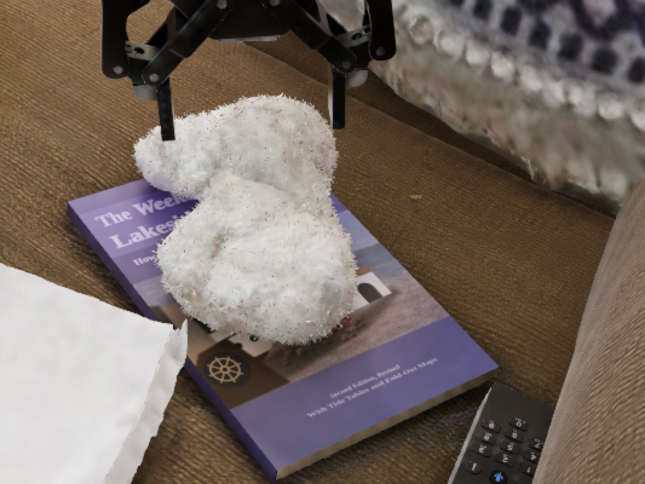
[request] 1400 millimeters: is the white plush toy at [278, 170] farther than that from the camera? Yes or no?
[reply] No.
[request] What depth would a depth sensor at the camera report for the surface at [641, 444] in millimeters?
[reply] 486 millimeters.
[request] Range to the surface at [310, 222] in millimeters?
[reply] 724 millimeters.
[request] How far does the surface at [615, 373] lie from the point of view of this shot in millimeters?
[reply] 550 millimeters.
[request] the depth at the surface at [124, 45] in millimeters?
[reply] 677 millimeters.
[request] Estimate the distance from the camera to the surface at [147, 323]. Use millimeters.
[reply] 686 millimeters.
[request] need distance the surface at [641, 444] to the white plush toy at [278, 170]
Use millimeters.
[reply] 322 millimeters.
